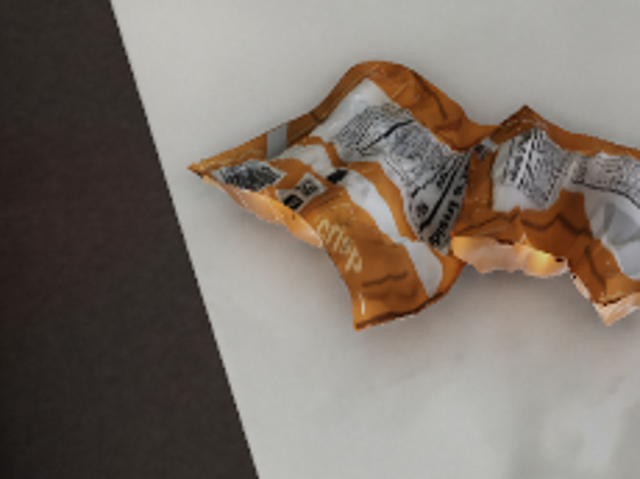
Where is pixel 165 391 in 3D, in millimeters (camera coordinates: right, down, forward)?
(-181, 178, 1450)

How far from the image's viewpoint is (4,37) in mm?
1779

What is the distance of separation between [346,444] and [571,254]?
14.1 centimetres

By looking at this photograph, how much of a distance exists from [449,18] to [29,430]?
918 mm

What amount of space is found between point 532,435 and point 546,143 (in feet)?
0.459

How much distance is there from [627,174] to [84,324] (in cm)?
105.3

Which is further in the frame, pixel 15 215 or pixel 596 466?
pixel 15 215

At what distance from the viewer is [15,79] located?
5.691 ft

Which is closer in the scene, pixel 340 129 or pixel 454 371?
pixel 454 371

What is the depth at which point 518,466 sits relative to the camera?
1.863 ft

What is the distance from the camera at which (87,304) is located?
5.008 feet

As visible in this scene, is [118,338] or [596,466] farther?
[118,338]

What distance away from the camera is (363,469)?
22.80 inches

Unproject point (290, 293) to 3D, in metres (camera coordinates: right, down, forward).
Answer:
(-0.015, 0.028, 0.633)

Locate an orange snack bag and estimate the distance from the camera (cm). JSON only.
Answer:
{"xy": [638, 249], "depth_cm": 55.2}

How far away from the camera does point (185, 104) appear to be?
70.8cm

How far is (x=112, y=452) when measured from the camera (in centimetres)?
142.0

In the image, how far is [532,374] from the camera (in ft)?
1.936
